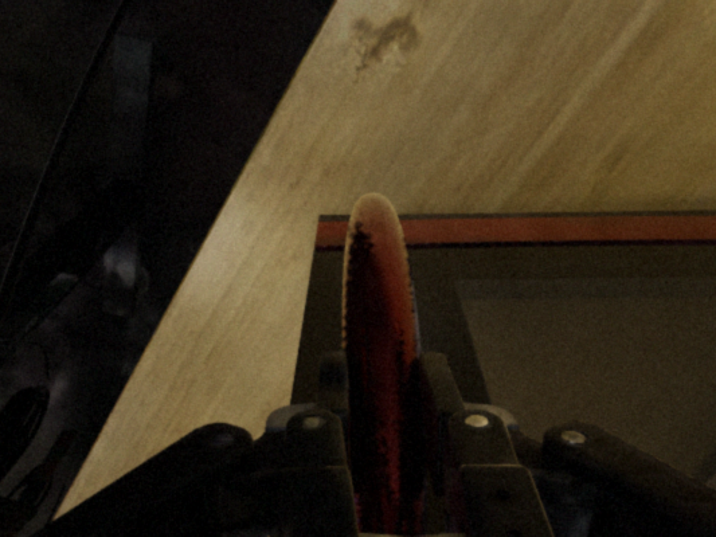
### Find the distance between the surface at [519, 145] and the camera. Answer in centimetres. Digits only.
36.5

### Is the surface at [23, 78] further away from the camera than the surface at [358, 120]? (yes/no)
Yes

### Given the surface at [411, 79] and the surface at [684, 486], return the one closer to the camera.
surface at [684, 486]

### Find the real distance, not the image one, between the surface at [367, 309] and the surface at [411, 79]. Answer in centimetres. Digits only.
21.3

